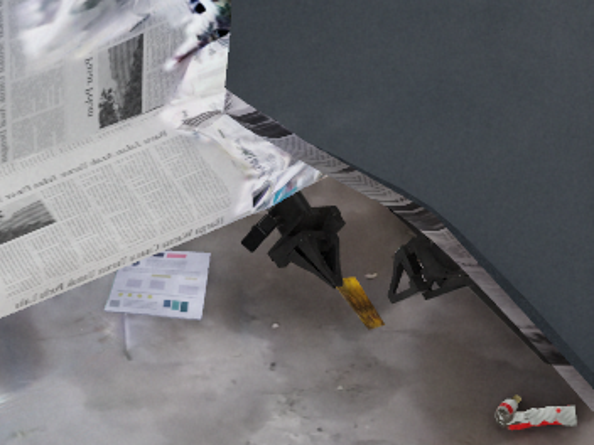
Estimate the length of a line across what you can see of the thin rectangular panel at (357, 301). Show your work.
Actual span ≈ 8.6 cm
Endpoints: (342, 278), (376, 328)
Span in the image = √((376 - 342)² + (328 - 278)²) = 60 px
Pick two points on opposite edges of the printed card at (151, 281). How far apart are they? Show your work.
Actual span ≈ 13.8 cm
Endpoints: (113, 278), (205, 287)
Span in the image = √((205 - 113)² + (287 - 278)²) = 92 px
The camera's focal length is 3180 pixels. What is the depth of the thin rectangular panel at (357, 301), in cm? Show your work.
Distance from the camera = focal length × actual span / span in the image = 3180 × 8.6 / 60 = 455.8 cm
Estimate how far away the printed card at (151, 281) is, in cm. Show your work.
Distance from the camera = focal length × actual span / span in the image = 3180 × 13.8 / 92 = 477.0 cm
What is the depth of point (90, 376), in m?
4.51
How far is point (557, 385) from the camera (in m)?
4.43
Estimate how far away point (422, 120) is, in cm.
376.9
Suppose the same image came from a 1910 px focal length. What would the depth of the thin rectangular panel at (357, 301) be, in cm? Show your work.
Distance from the camera = focal length × actual span / span in the image = 1910 × 8.6 / 60 = 273.8 cm
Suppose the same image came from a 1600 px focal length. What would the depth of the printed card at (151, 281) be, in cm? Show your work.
Distance from the camera = focal length × actual span / span in the image = 1600 × 13.8 / 92 = 240.0 cm
